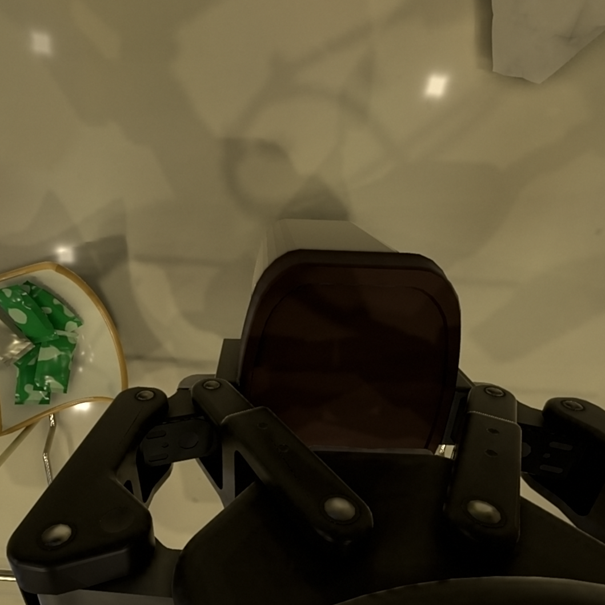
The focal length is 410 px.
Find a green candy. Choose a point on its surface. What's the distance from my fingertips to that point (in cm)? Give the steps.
Where the fingertips would meet: at (324, 355), depth ≈ 17.1 cm
Green candy: at (38, 329), depth ≈ 23.1 cm
Forward = object depth − fingertip depth = 23.1 − 17.1 = 6.0 cm
Right of the fingertips ≈ -15.0 cm
Down from the fingertips ≈ -1.5 cm
Straight-line distance = √(forward² + right² + down²) = √(6.0² + (-15.0)² + (-1.5)²) = 16.2 cm
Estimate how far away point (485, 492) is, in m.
0.077
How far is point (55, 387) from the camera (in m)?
0.249
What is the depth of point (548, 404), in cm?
11.4
